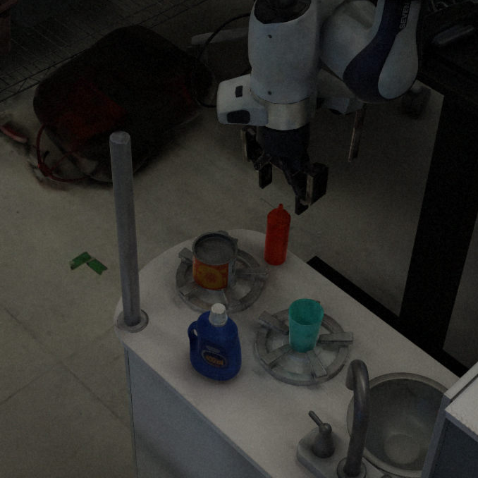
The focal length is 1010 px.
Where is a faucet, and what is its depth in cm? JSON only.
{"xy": [359, 378], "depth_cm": 120.6}
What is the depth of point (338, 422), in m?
1.355
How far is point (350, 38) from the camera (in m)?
1.231
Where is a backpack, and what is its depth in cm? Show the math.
Position in the image: (136, 64)
Edges: (37, 160), (190, 54)
Span in the image = sqrt((190 - 37)^2 + (160 - 54)^2) = 186 px
Actual span ≈ 42.9 cm
Depth = focal length * actual span / span in the image = 1010 * 42.9 / 186 = 233.0 cm
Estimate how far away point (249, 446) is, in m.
1.322
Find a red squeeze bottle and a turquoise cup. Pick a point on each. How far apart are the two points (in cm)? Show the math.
Red squeeze bottle: at (273, 236), depth ≈ 151.0 cm
Turquoise cup: at (303, 321), depth ≈ 143.0 cm
Offset in the image plane ≈ 12.6 cm
Depth offset = 151.0 - 143.0 = 8.0 cm
Total distance = sqrt(offset in the image plane^2 + depth offset^2) = sqrt(12.6^2 + 8.0^2) = 14.9 cm
